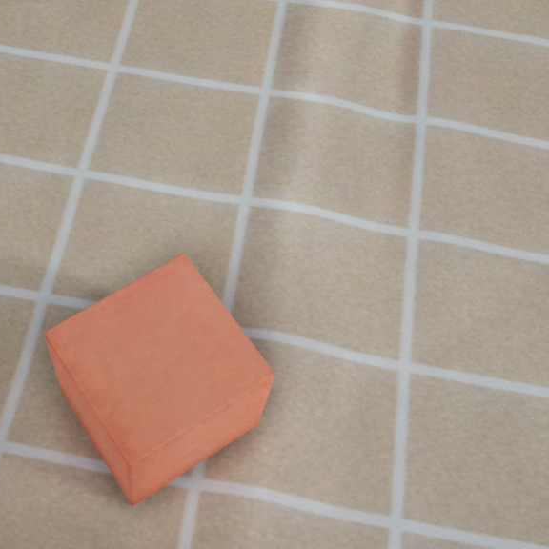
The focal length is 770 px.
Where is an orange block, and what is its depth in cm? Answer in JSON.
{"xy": [188, 379], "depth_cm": 15.3}
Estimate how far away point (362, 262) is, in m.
0.206
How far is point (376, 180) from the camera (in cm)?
21.9
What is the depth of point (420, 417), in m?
0.188
